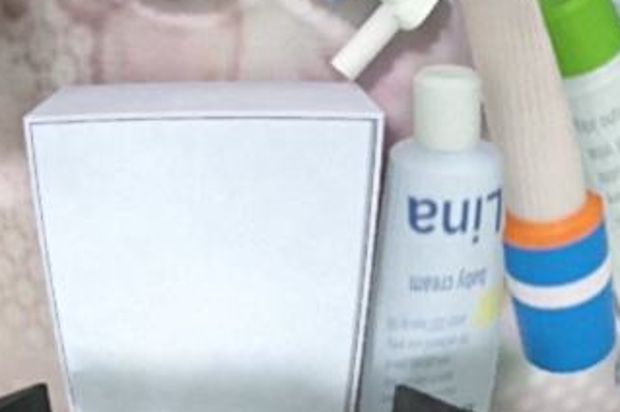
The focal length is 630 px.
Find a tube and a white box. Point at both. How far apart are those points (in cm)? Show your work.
Tube: pixel (576, 302), depth ≈ 18.3 cm
White box: pixel (197, 236), depth ≈ 16.8 cm
Offset in the image plane ≈ 12.1 cm
Depth offset = 18.3 - 16.8 = 1.5 cm
Straight-line distance = sqrt(offset in the image plane^2 + depth offset^2) = sqrt(12.1^2 + 1.5^2) = 12.2 cm
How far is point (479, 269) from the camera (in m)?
0.189
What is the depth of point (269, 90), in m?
0.176
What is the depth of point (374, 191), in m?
0.163
